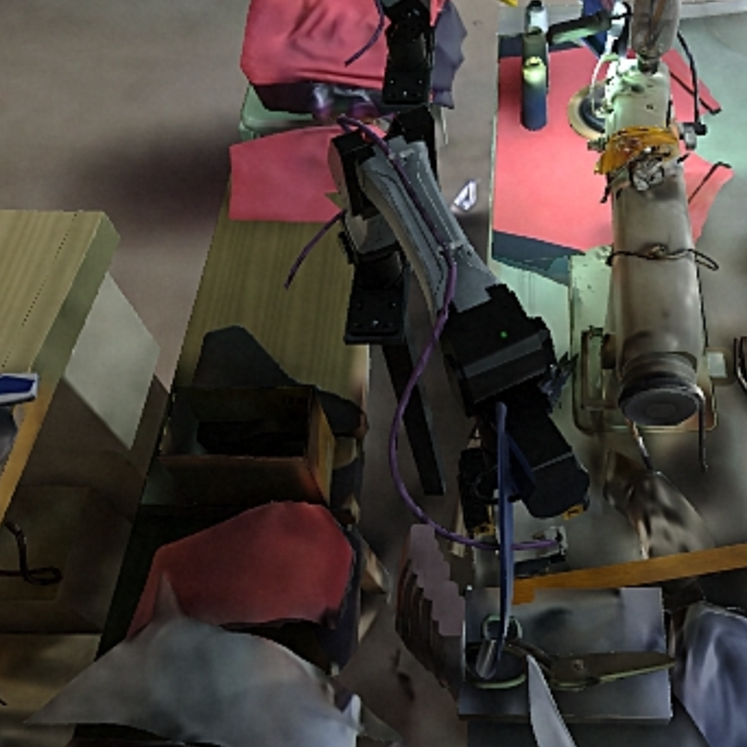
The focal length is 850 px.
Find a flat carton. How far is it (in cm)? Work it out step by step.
Pixel: (551, 627)
Edges: (517, 621), (664, 621)
Size in the image = 664 - 517 = 147 px
True size ≈ 15.2 cm
Distance from the camera = focal length * true size / size in the image = 850 * 15.2 / 147 = 87.9 cm
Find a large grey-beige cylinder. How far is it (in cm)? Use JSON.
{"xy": [641, 311], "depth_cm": 89.4}
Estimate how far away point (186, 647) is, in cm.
115.7
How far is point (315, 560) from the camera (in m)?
1.215
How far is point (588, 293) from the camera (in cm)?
116.9
